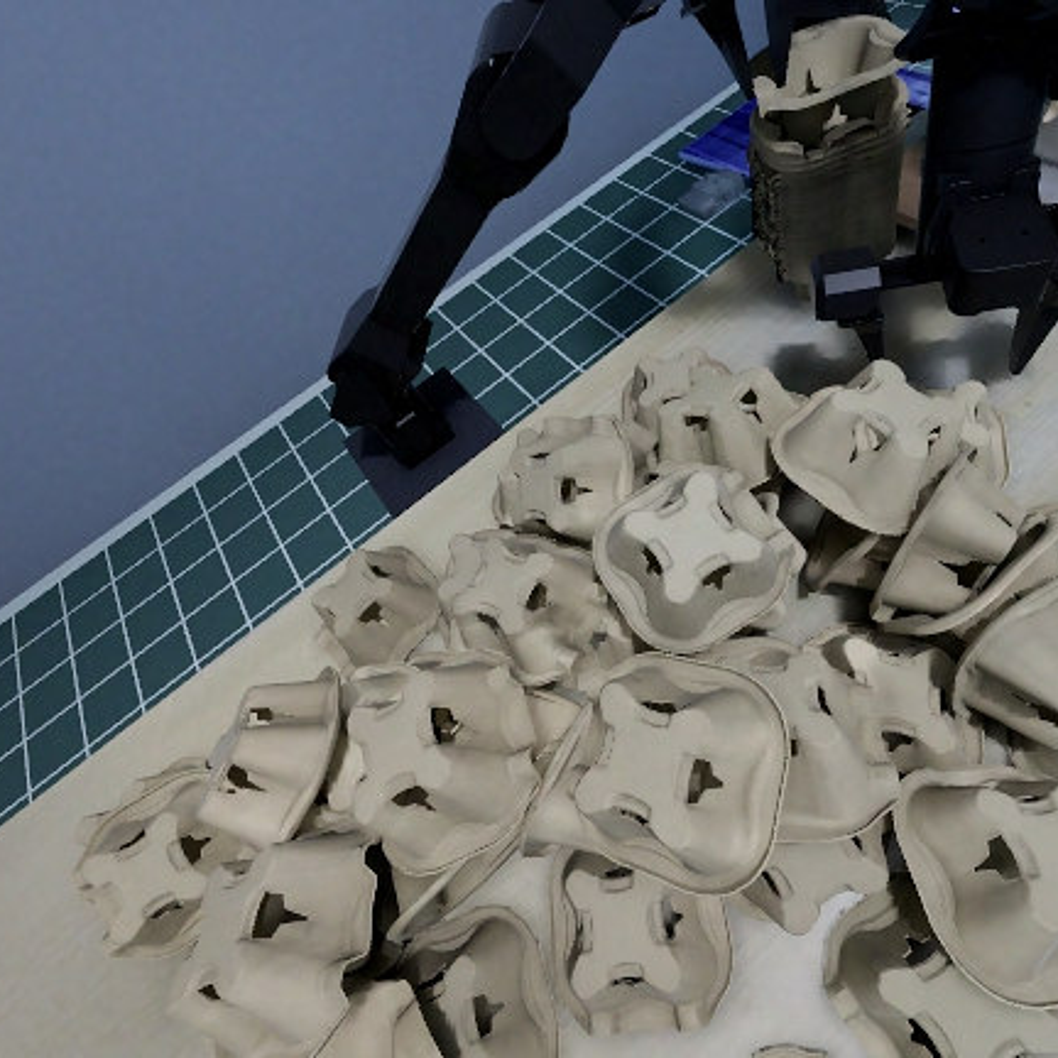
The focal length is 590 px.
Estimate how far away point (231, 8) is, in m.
0.834
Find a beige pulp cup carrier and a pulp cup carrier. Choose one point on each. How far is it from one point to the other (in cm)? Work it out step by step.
Beige pulp cup carrier: pixel (904, 488), depth ≈ 32.7 cm
Pulp cup carrier: pixel (640, 949), depth ≈ 31.5 cm
Gap in the image plane ≈ 28.8 cm
Depth gap = 32.7 − 31.5 = 1.2 cm
Total distance = √(gap in the image plane² + depth gap²) = √(28.8² + 1.2²) = 28.8 cm
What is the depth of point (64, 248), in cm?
88.4
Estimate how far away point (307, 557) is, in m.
1.007
